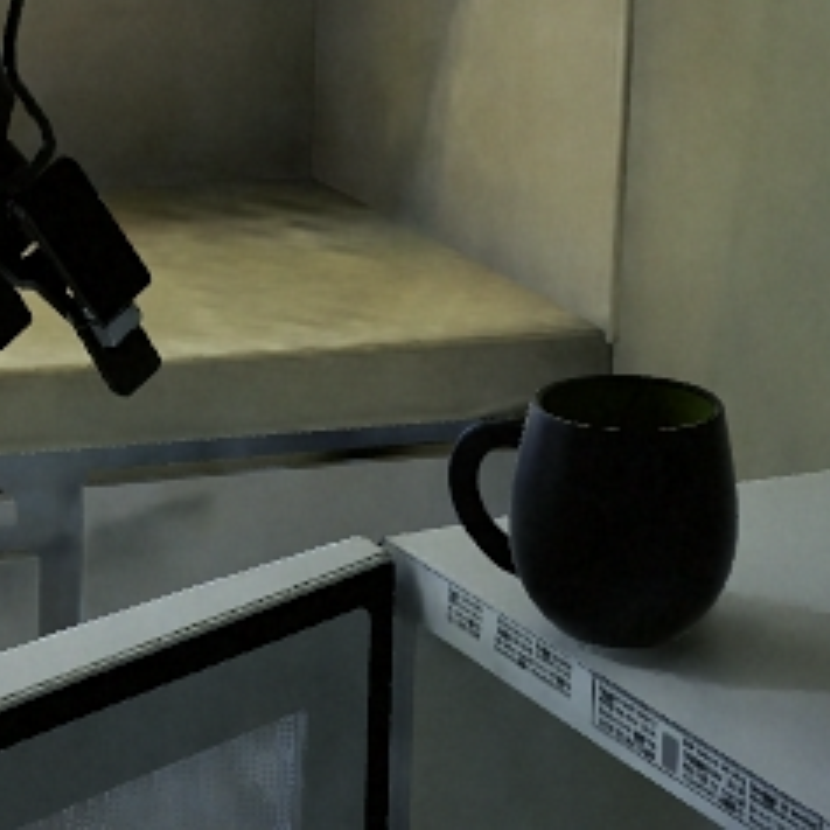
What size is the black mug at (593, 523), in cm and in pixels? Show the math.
Actual span ≈ 13.0 cm
Opposite edges: (593, 374), (593, 644)
Span in pixels = 644 - 374 = 270 px
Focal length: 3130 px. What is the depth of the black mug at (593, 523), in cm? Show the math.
Distance = focal length · actual span / span in pixels = 3130 · 13.0 / 270 = 150.7 cm
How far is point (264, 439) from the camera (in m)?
2.332
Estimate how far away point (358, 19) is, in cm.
273.8
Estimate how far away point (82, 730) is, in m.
1.402
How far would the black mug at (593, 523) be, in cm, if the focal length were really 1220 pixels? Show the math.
Distance = focal length · actual span / span in pixels = 1220 · 13.0 / 270 = 58.7 cm
